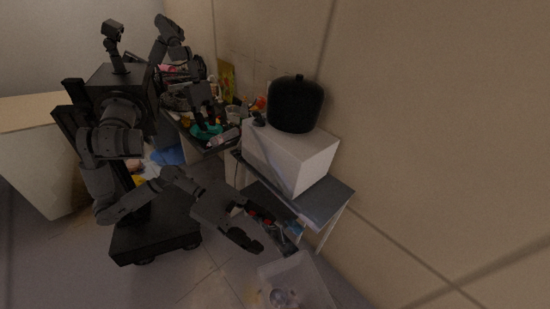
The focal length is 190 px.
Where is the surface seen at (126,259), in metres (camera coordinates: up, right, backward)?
(-0.678, -0.954, -1.214)

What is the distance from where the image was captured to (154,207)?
140.4 cm

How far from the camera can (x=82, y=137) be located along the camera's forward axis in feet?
1.799

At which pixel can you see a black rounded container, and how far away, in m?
(294, 116), 0.956 m

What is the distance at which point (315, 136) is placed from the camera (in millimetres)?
1055

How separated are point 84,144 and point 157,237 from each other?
922 mm

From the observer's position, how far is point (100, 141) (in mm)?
560

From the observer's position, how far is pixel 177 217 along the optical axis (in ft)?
4.471

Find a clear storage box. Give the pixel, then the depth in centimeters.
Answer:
(312,288), 145.9 centimeters

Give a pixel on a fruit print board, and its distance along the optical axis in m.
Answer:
[228,82], 1.697 m

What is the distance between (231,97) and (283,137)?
3.113 feet

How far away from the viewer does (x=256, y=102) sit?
140.8 centimetres

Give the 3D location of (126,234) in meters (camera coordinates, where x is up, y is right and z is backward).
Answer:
(-0.523, -0.965, -1.228)

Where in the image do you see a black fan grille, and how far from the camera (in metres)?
(185, 106), 1.544 metres

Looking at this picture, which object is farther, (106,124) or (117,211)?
(117,211)

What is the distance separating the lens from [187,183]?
720mm

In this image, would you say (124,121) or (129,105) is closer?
(124,121)

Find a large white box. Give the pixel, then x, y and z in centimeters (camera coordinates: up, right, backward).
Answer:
[279,153], at (0.7, 2.4, -95.4)

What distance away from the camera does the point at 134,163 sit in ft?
6.897

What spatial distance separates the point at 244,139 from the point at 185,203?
2.481 ft

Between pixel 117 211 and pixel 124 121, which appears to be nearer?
pixel 124 121

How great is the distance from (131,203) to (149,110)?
0.400 m

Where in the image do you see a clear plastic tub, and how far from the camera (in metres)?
(233, 118), 1.470 metres
